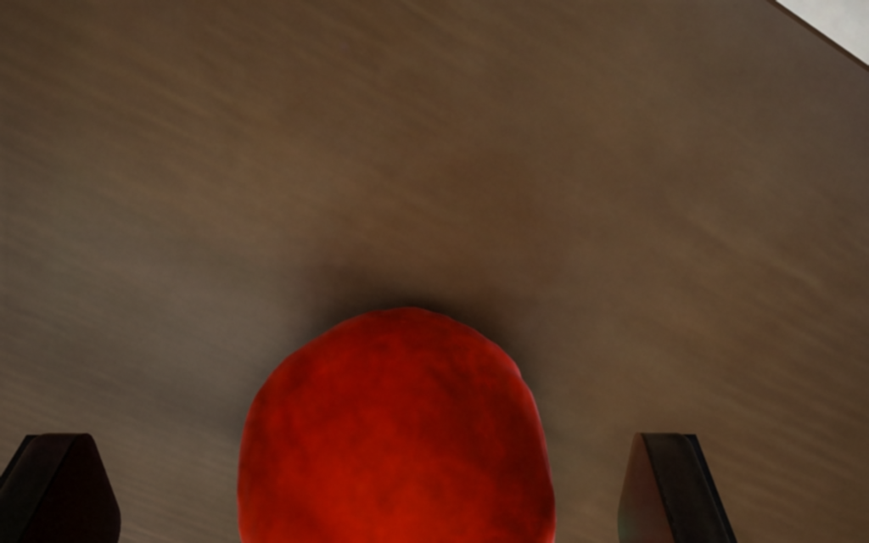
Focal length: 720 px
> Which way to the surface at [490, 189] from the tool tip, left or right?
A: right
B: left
A
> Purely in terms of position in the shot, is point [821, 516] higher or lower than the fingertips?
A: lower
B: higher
A
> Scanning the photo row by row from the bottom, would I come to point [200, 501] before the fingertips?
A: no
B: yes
B
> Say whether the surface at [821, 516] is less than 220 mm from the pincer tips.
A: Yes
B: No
A
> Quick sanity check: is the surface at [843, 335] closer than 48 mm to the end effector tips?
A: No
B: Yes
A
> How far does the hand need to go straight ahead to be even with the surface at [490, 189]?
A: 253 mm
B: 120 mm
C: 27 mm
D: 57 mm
C
